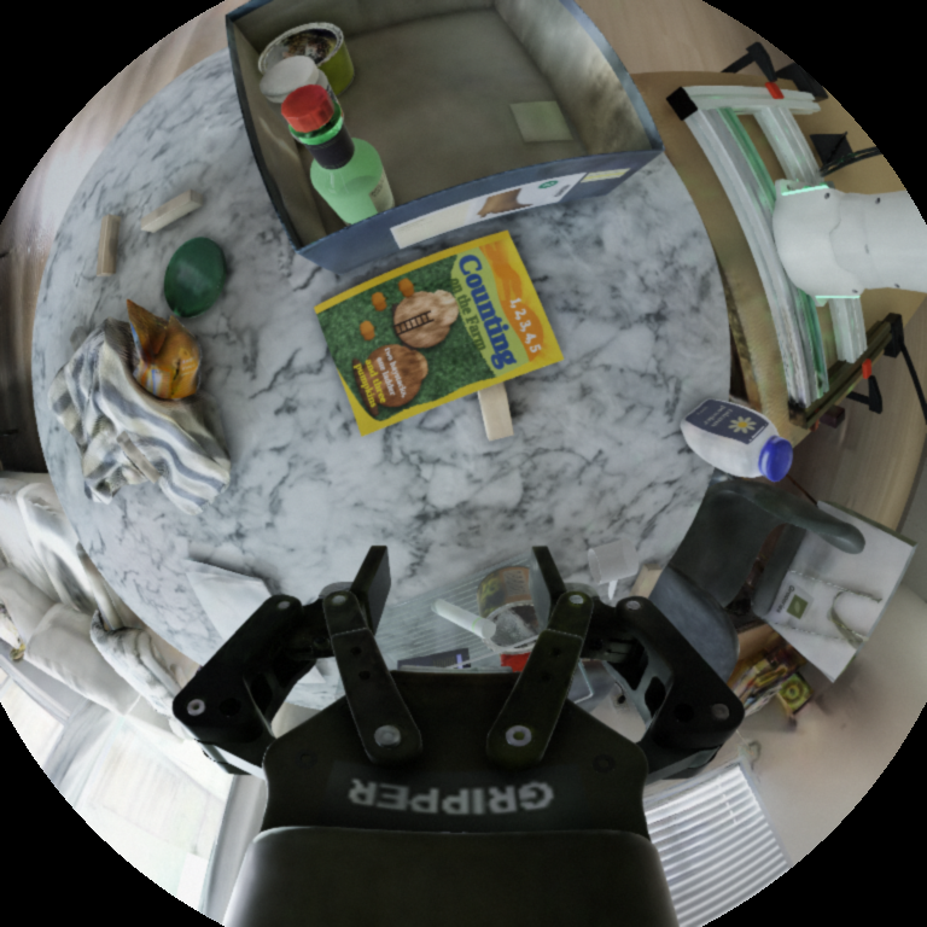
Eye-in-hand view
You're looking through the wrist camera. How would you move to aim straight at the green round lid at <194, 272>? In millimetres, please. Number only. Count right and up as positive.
(-274, 205)
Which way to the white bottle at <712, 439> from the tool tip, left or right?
right
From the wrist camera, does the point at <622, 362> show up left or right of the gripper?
right
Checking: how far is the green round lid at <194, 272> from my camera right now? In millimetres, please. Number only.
259
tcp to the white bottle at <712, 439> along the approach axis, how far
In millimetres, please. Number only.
151
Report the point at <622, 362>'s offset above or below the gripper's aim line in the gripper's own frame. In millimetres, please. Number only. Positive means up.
95
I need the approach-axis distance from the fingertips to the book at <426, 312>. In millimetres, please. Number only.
176
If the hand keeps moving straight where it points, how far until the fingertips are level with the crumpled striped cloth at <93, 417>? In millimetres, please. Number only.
112
